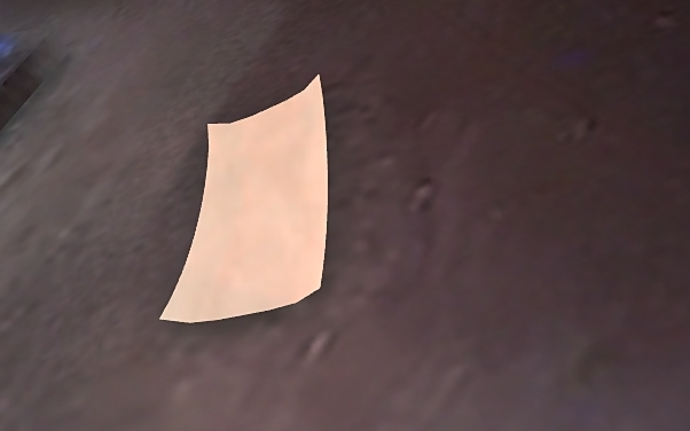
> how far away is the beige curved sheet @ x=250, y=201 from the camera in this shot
Roughly 24.3 centimeters from the viewpoint.
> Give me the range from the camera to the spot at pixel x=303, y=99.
26.2 centimeters, roughly.
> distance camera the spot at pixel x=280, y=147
The camera is 25.5 centimeters from the spot at pixel x=280, y=147.
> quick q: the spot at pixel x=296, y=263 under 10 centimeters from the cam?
No.
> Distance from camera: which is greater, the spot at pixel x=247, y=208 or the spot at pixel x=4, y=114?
The spot at pixel x=4, y=114 is deeper.
